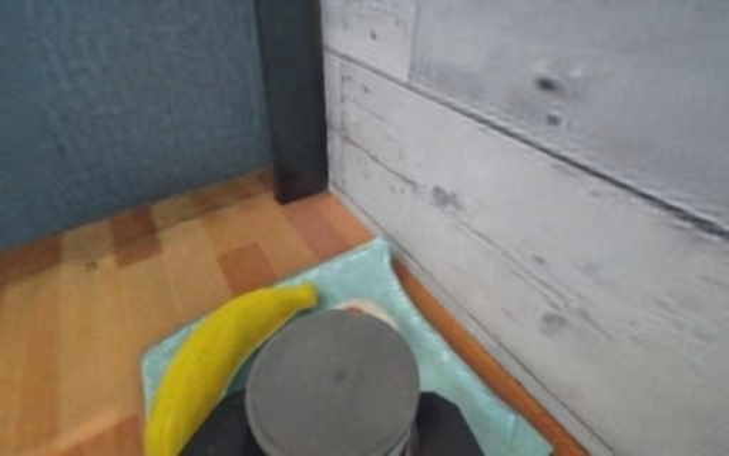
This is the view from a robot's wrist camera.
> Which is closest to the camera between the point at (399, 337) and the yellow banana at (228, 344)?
point at (399, 337)
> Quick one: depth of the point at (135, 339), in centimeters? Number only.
18.7
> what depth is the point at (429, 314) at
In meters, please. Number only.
0.205
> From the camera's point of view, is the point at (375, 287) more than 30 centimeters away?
no
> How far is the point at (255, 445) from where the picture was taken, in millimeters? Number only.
85
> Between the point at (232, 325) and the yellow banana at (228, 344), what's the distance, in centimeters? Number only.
0.8
